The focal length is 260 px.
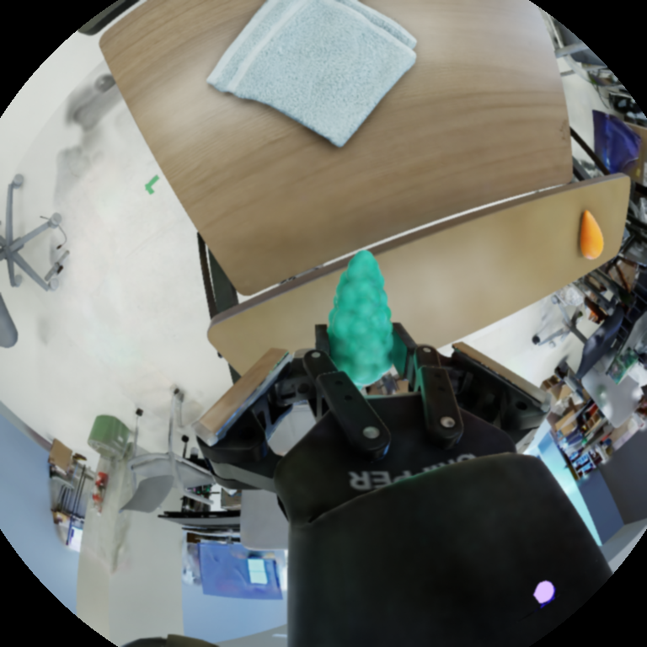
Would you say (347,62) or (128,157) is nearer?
(347,62)

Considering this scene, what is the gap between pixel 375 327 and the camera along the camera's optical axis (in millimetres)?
138

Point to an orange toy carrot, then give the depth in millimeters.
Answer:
(592, 243), 194 millimeters

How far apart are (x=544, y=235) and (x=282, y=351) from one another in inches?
11.78

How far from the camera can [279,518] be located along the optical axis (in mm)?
641

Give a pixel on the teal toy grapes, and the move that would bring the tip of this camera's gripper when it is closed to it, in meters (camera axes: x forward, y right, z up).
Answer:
(355, 330), offset (-0.035, -0.006, 0.004)

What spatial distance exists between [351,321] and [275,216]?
0.722ft

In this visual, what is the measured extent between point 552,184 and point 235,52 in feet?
1.657

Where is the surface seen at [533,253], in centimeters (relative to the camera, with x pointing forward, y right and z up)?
(22.2, 23.5, 7.8)

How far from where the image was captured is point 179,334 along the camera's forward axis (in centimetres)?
121.8

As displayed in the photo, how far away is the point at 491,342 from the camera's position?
1608 millimetres

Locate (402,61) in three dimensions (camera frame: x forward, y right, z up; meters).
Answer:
(0.177, 0.086, 0.287)

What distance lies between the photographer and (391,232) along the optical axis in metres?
0.330

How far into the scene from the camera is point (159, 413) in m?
1.601

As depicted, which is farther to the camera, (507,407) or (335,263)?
(335,263)

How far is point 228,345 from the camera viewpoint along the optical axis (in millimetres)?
244

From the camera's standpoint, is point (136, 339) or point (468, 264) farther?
point (136, 339)

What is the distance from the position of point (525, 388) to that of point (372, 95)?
0.297m

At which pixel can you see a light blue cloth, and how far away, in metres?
[283,50], 0.163 metres

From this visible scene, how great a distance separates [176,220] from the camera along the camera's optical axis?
0.884 metres
